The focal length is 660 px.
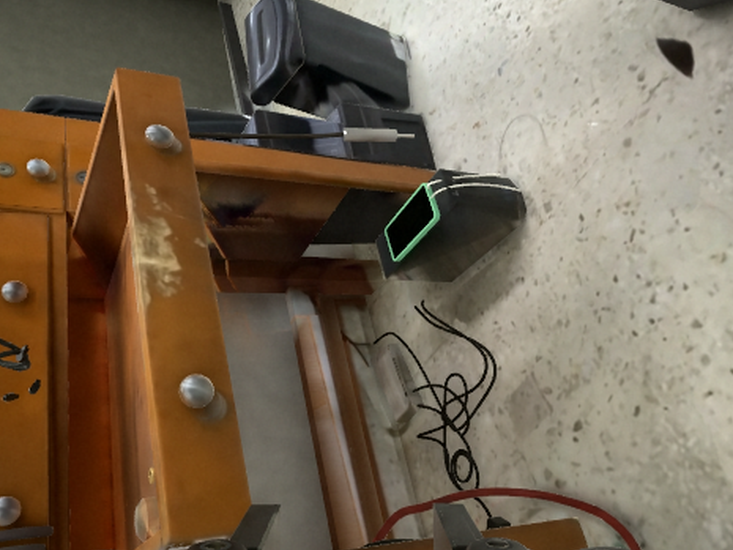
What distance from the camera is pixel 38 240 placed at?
890 millimetres

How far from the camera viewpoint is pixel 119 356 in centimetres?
96.1

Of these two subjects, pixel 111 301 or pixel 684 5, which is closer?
pixel 684 5

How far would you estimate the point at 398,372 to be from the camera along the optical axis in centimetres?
149.9

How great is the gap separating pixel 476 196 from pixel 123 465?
0.705 meters

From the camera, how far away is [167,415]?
0.556 m

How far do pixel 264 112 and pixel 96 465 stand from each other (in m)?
0.720

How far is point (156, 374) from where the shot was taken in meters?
0.571

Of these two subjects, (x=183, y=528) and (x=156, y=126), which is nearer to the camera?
(x=183, y=528)

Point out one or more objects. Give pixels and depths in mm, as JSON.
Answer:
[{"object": "dark plastic bin", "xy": [279, 29], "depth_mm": 1295}, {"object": "red gas hose", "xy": [615, 527], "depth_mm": 989}]

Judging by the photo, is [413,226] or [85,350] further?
[413,226]

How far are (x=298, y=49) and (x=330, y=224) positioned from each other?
391 mm

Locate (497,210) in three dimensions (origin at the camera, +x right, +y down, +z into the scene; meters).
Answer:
(0.230, -0.114, 1.169)

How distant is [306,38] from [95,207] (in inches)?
24.51

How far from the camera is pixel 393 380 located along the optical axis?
1.515 m

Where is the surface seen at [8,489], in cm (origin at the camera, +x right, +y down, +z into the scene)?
(-39.0, 23.4, 71.5)

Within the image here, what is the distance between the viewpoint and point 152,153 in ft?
2.296

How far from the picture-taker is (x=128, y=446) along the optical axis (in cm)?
86.9
